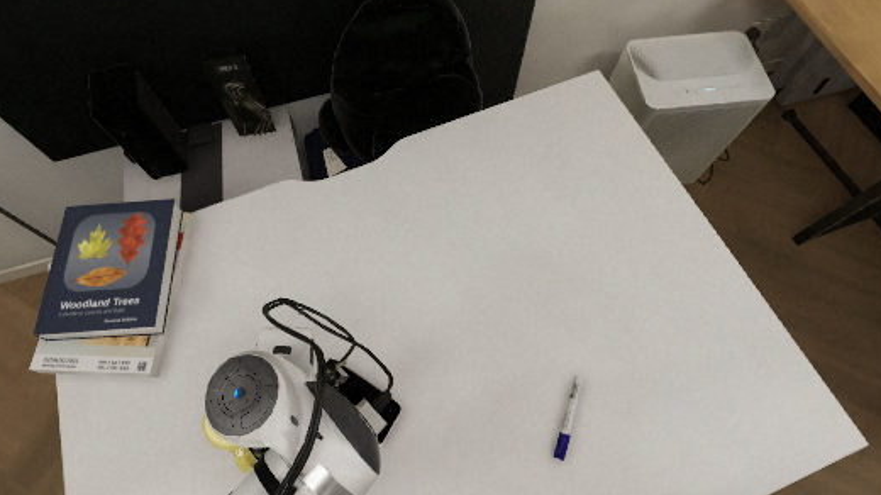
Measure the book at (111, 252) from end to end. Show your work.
Actual span ~ 23.9 cm
Endpoints: (98, 338), (119, 203)
Span in pixels = sqrt((119 - 98)**2 + (338 - 203)**2) = 137 px
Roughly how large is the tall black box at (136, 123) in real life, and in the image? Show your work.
Actual span ~ 30.1 cm
Endpoints: (96, 69), (174, 174)
Span in pixels = sqrt((174 - 96)**2 + (174 - 69)**2) = 131 px
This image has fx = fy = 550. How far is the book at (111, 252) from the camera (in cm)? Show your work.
Distance = focal length * actual span / span in pixels = 550 * 23.9 / 137 = 95.9 cm
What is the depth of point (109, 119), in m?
1.096
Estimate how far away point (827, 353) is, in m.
1.587
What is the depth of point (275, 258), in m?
1.034
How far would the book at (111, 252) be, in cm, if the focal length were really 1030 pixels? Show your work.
Distance = focal length * actual span / span in pixels = 1030 * 23.9 / 137 = 179.7 cm
